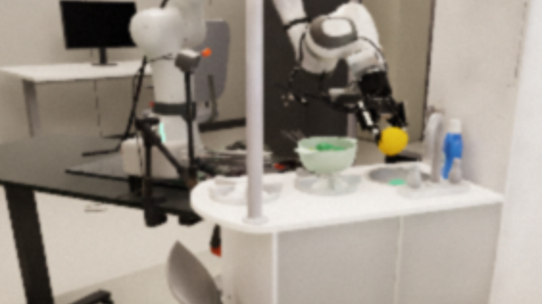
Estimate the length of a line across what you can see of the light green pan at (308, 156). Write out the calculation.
Actual size ≈ 11.0 cm
Edge pixels: (299, 154), (355, 154)
Size in pixels = 355 − 299 = 56 px
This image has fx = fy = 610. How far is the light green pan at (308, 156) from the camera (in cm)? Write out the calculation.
Depth = focal length × actual size / size in pixels = 610 × 11.0 / 56 = 119.8 cm
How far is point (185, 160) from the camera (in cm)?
155.8
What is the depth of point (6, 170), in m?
1.876
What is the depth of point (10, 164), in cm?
194.8
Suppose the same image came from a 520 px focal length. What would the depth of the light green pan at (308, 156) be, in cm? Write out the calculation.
Depth = focal length × actual size / size in pixels = 520 × 11.0 / 56 = 102.1 cm
